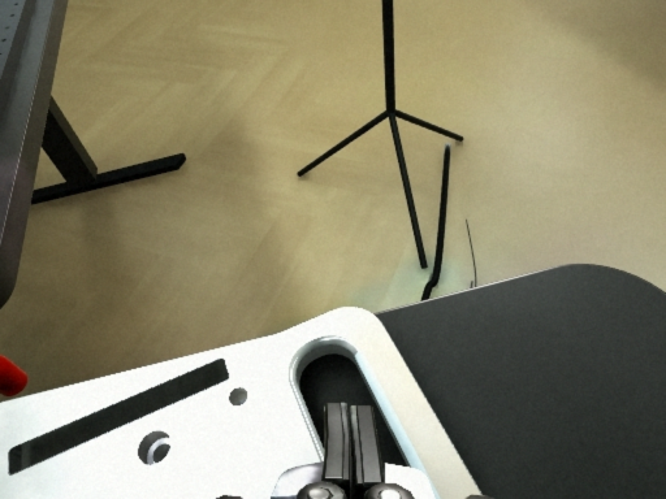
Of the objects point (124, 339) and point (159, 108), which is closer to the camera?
point (124, 339)

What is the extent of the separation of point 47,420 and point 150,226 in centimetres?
122.1

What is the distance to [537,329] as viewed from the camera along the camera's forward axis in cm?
23.9

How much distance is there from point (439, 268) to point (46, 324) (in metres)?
0.956

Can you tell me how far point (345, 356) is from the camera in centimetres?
24.2

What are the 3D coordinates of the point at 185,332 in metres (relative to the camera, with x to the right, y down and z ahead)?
(-0.341, 0.191, 1.136)

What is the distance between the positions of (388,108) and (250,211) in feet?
1.562

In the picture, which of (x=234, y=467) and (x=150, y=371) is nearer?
(x=234, y=467)

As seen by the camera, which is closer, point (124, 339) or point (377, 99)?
point (124, 339)

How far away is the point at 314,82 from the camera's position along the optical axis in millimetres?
1725

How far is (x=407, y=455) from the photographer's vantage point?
0.191 metres

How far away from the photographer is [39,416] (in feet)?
0.718

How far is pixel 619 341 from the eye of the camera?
0.230 meters

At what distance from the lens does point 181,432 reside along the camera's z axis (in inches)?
8.14

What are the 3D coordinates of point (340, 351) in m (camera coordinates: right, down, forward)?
(0.003, 0.048, 0.232)

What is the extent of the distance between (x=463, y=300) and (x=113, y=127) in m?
1.719

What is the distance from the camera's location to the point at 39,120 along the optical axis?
1.507ft
